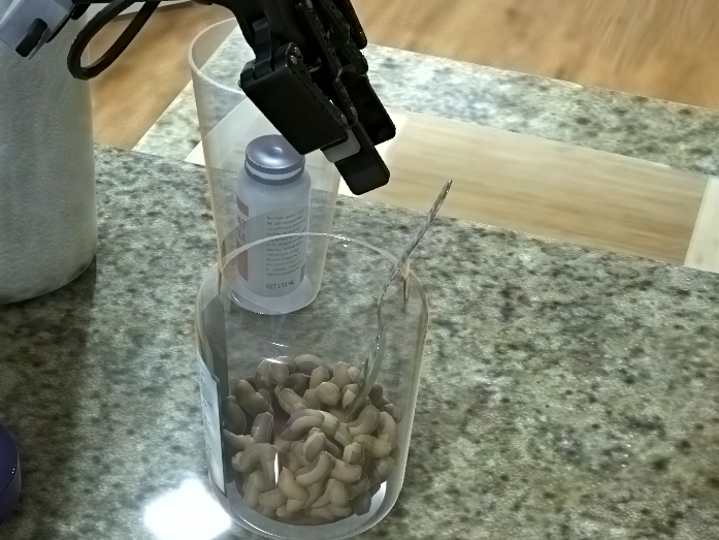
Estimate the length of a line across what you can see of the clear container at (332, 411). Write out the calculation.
Real span: about 12.2 cm
Edge pixels: (199, 374), (420, 374)
Apparent span = 420 - 199 = 221 px
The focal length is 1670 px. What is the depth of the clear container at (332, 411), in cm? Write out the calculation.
Distance = focal length * real span / apparent span = 1670 * 12.2 / 221 = 92.2 cm
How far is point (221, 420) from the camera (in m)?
0.926
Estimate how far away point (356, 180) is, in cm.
85.4
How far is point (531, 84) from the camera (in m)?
1.678
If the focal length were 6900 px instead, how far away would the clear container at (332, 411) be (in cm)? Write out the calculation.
Distance = focal length * real span / apparent span = 6900 * 12.2 / 221 = 380.9 cm
